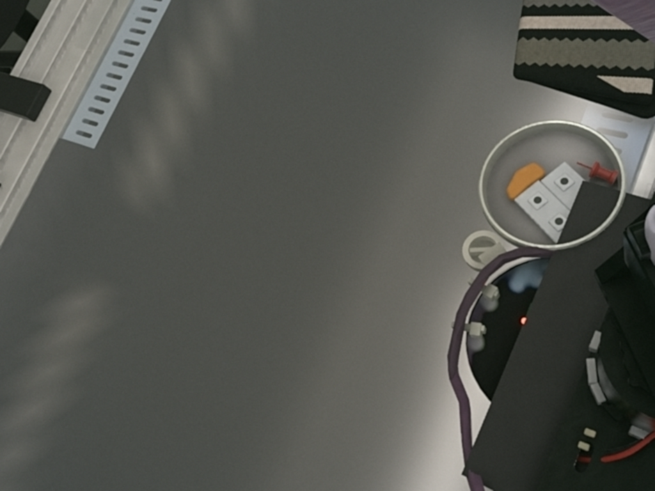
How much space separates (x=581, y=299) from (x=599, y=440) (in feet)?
0.248

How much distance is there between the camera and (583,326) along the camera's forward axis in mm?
370

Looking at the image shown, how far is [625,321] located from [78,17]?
530mm

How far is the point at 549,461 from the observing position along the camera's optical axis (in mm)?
345

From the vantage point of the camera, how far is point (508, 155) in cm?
42.1

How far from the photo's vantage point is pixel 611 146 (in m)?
0.393

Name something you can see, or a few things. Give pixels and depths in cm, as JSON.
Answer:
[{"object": "small orange block", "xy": [526, 176], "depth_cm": 40.8}, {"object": "red push pin", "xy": [609, 174], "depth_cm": 38.9}]

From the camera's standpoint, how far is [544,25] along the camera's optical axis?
42.9cm

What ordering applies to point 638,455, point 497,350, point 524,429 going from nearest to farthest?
point 638,455, point 524,429, point 497,350

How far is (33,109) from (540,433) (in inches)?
18.39

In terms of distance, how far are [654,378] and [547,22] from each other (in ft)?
0.810

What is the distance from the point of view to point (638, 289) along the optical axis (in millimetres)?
289

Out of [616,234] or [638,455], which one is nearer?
[638,455]

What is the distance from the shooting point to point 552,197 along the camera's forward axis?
400mm

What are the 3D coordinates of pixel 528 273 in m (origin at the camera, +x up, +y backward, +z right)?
(-0.016, -0.403, 0.118)

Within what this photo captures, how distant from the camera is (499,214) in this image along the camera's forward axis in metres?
0.411

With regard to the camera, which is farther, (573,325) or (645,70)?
(645,70)

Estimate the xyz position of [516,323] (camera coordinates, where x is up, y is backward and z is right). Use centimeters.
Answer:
(-4.5, -39.6, 10.9)
